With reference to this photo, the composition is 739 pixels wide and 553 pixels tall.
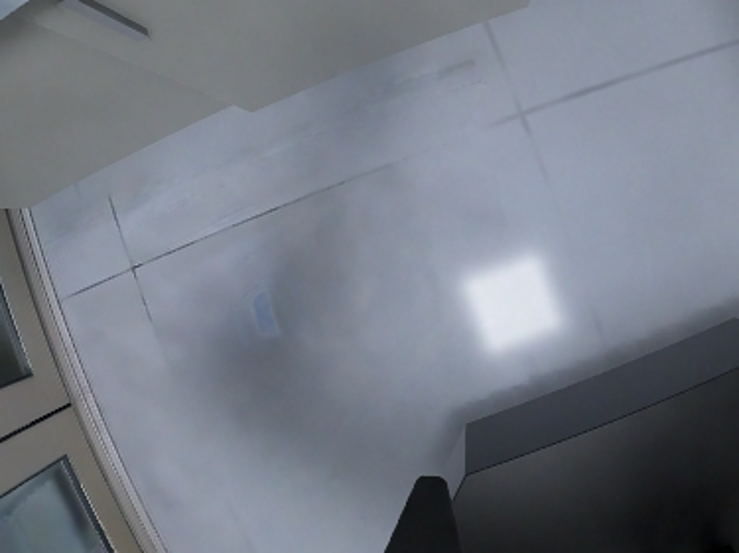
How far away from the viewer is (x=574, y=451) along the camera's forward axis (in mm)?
783

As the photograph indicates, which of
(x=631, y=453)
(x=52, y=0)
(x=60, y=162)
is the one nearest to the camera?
(x=52, y=0)

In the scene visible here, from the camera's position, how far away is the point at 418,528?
3.69 inches

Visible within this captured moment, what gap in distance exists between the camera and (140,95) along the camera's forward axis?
75.9cm

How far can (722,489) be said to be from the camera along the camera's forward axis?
0.756m

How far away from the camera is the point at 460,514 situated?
817 millimetres

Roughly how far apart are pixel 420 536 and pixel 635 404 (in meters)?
0.787

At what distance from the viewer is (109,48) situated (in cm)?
53.8

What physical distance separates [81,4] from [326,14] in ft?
1.015

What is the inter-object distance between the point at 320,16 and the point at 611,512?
2.395 ft

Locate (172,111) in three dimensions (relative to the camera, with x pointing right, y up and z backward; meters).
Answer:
(-0.289, 0.233, -0.874)

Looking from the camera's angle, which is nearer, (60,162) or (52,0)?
(52,0)

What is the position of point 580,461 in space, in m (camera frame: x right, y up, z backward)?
(0.271, -0.247, -0.783)

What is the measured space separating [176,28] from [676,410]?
2.436 feet

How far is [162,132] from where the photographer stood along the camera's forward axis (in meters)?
0.958

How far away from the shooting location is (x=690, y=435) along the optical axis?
0.756 meters

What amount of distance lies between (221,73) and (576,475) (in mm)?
681

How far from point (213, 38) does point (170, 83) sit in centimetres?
17.1

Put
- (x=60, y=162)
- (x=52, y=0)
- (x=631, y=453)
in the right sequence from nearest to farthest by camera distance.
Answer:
(x=52, y=0), (x=631, y=453), (x=60, y=162)

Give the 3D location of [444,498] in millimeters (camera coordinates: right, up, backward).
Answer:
(12, -37, -101)

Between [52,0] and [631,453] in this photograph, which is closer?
[52,0]

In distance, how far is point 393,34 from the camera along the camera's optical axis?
818 millimetres
